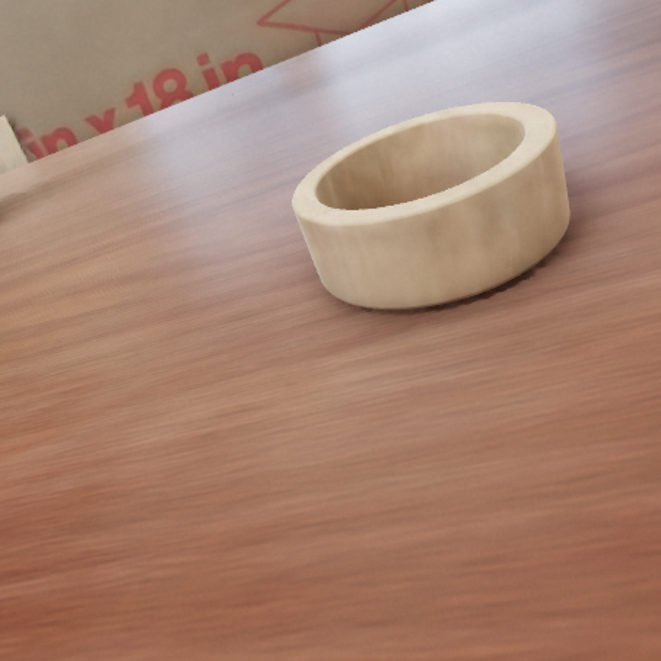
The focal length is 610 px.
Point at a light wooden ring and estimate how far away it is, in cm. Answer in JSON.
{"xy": [483, 169], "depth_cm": 10.8}
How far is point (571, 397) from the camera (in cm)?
6.5
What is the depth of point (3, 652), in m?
0.066
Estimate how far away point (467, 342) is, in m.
0.079
